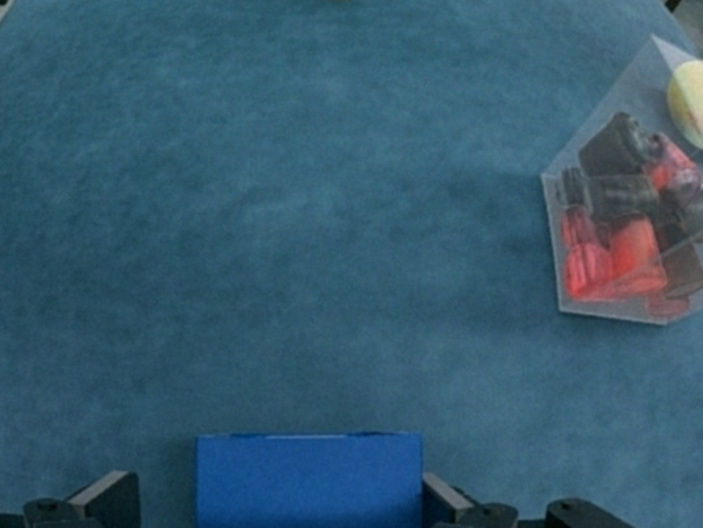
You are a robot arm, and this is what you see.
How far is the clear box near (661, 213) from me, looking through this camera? Around 5.3 in.
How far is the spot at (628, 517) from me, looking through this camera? Around 6.6 in.
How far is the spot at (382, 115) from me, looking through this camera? Around 9.2 in.
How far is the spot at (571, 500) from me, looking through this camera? Around 3.2 in.
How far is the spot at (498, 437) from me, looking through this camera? Around 7.0 in.
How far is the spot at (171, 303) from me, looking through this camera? Around 7.1 in.
